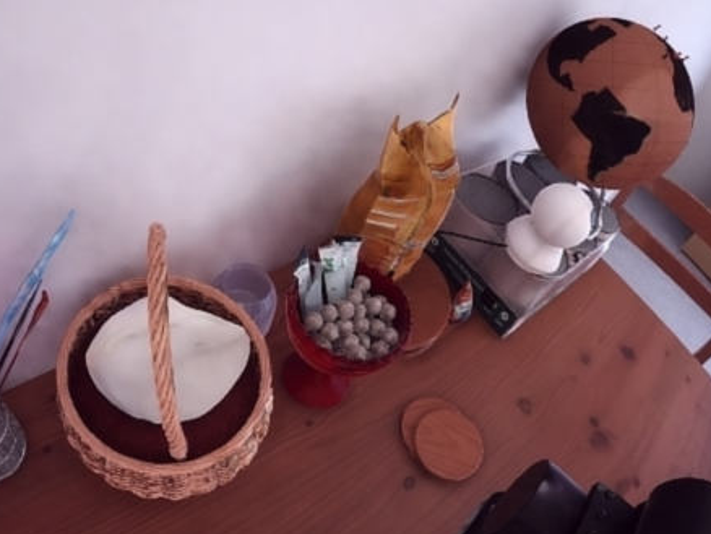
Camera-to-long blue stick at (44, 258) range? Use centimetres. Roughly is fine. Return JSON. Answer: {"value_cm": 32}
Figure out whether pixel (484, 442) or the chair at (692, 286) is nearer the camera. Return JSON. Answer: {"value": "pixel (484, 442)"}
Tell me the distance from the viewpoint to the brown globe at (611, 91). Use centimetres. Roughly is fine. Return JSON. Answer: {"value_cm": 56}
Quick one: depth of the golden-brown bag at (424, 193)? Use centimetres. Roughly is fine. Return JSON. Answer: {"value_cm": 52}
Is the red glass footed bowl at (331, 380) more than 30 cm from where the picture was taken? Return JSON. Answer: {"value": true}
Can you tell how far the brown wicker basket at (216, 468) is from the camera? Use centimetres. Roughly is fine. Return JSON. Answer: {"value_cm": 40}
Compared with pixel (650, 476), is pixel (273, 507) farther from the camera? Return JSON. Answer: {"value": false}
What distance is pixel (572, 336) from the camera at? Use centimetres. Roughly is fine. Return JSON. Answer: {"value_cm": 76}
